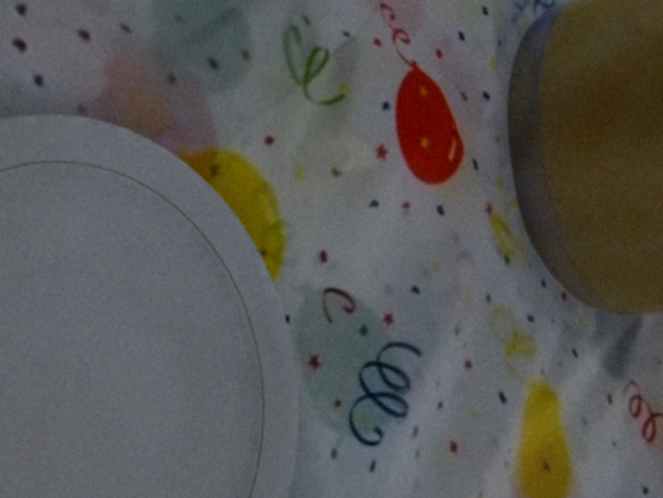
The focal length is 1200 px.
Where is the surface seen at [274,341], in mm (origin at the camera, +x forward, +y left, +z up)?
(359, 17, -28)

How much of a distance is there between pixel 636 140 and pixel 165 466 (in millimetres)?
209

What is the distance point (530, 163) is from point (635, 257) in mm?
53

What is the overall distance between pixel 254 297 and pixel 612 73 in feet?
0.56

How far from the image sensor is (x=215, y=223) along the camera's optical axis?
34.9cm

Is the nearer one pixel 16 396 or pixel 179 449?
pixel 16 396

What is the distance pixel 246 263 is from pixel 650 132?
162mm

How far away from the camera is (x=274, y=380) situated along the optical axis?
0.36 metres

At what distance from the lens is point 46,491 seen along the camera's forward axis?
0.996 ft

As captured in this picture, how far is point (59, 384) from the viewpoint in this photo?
1.020 feet

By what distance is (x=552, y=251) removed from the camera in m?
0.47

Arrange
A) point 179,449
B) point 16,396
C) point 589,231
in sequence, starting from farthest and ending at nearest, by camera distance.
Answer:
point 589,231, point 179,449, point 16,396

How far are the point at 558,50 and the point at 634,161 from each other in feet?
0.19

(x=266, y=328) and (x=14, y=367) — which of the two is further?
(x=266, y=328)

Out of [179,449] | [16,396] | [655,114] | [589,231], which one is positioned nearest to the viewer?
[16,396]

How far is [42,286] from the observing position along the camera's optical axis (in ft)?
1.02

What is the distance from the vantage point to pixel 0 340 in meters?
0.30

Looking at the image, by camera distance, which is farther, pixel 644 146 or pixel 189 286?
pixel 644 146

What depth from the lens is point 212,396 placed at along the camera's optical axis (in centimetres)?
34.6

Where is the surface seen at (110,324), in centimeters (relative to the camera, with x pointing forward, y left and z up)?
(32.5, 6.0, -2.1)

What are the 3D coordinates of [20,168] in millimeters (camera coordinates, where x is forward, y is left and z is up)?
(305, 80, 21)

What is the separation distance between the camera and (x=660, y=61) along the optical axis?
0.43 meters
